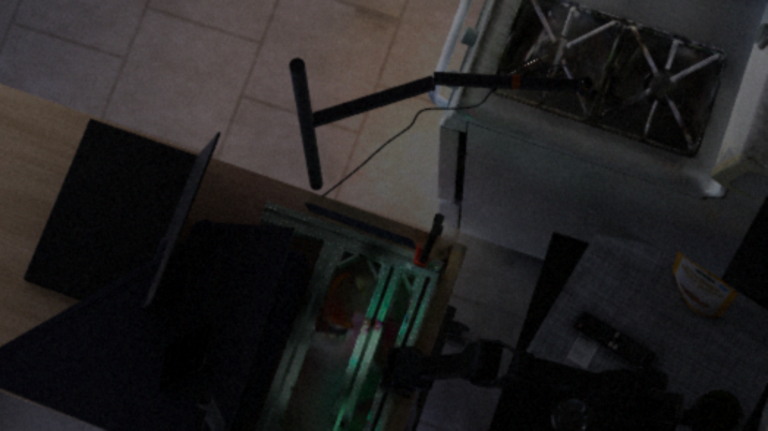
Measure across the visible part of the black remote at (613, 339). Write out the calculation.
True span ≈ 16.8 cm
Edges: (577, 318), (650, 362)
Span in pixels = √((650 - 577)² + (362 - 318)²) = 85 px
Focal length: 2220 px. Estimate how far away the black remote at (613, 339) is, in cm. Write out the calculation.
Distance from the camera = focal length · true span / span in pixels = 2220 · 16.8 / 85 = 438.8 cm
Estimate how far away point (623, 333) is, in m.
4.465
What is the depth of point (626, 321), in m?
4.473
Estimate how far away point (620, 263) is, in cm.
451.2
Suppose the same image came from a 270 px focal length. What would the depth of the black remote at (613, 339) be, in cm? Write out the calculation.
Distance from the camera = focal length · true span / span in pixels = 270 · 16.8 / 85 = 53.4 cm
